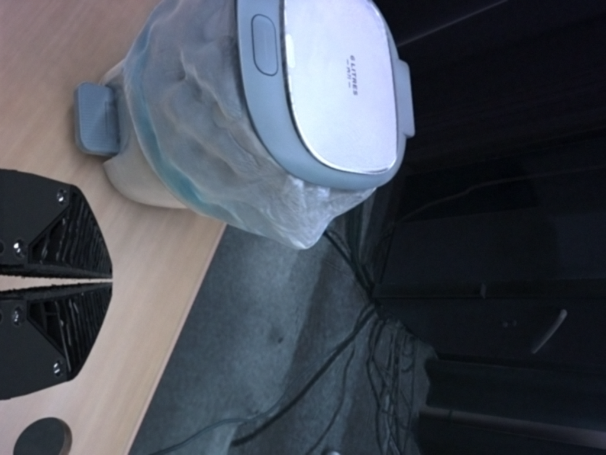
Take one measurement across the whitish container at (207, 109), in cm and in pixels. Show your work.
Real size ≈ 23.7 cm
Edges: (142, 28), (314, 243)
Size in pixels = √((314 − 142)² + (243 − 28)²) = 275 px
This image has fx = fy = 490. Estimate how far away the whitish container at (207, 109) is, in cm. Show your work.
Distance from the camera = focal length × real size / size in pixels = 490 × 23.7 / 275 = 42.2 cm
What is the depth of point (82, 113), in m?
0.467
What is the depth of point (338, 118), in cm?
39.2
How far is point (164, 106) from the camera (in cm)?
38.5
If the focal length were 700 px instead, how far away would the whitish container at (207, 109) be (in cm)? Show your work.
Distance from the camera = focal length × real size / size in pixels = 700 × 23.7 / 275 = 60.3 cm
